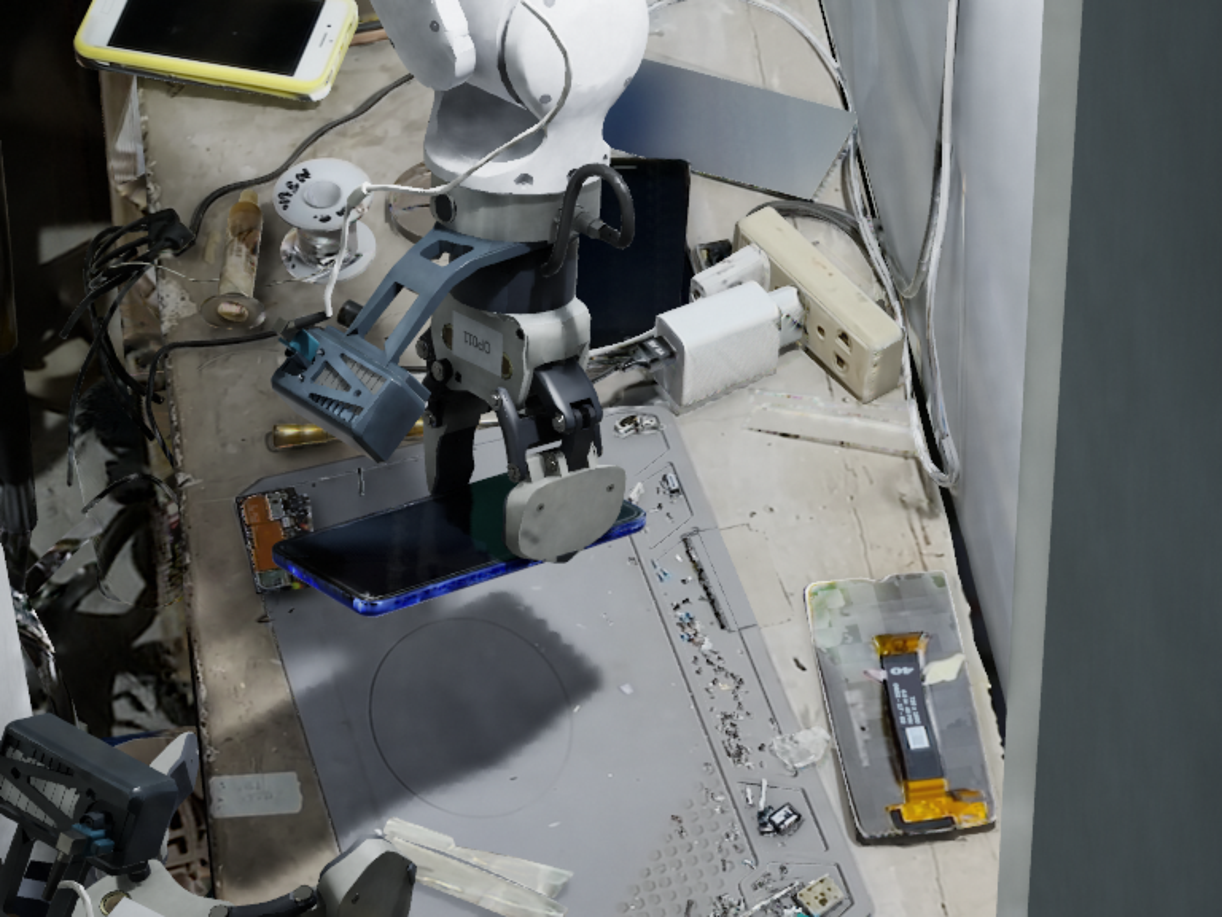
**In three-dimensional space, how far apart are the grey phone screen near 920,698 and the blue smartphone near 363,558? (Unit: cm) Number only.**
29

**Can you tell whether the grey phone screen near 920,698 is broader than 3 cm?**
Yes

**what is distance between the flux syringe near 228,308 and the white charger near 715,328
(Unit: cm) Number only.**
26

